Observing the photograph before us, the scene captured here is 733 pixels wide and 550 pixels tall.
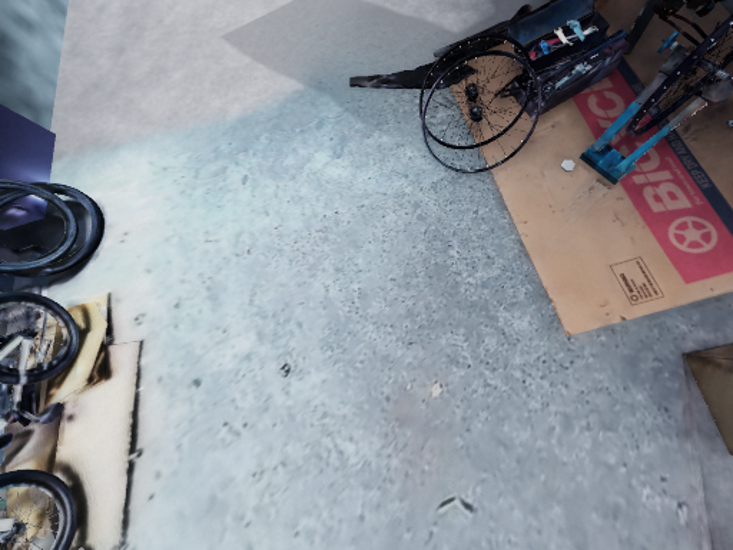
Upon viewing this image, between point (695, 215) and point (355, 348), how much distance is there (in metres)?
1.447

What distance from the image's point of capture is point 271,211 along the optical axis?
1.684 meters

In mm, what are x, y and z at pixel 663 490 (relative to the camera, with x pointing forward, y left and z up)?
(1023, -994, -721)

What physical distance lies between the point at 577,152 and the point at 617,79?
39.6cm

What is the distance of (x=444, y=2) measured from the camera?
67.77 inches

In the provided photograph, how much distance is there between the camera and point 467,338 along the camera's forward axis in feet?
4.225

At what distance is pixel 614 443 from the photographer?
1084mm

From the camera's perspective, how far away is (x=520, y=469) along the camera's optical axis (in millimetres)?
1135

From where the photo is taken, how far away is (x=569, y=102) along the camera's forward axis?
1.407 m

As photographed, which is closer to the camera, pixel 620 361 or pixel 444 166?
pixel 620 361

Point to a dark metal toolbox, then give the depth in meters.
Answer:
(544, 20), 1.353 meters

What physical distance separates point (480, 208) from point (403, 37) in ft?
3.732

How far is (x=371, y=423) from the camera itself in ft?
4.271

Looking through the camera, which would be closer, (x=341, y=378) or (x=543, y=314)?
(x=543, y=314)

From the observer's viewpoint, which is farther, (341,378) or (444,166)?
(444,166)

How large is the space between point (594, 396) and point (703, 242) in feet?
2.321

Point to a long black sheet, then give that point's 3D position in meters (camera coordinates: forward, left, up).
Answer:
(400, 79), at (1.666, -0.183, 1.066)

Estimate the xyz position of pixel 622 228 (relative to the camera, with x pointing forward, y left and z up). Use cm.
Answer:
(123.0, -102.9, 18.7)

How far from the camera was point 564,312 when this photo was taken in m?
1.212
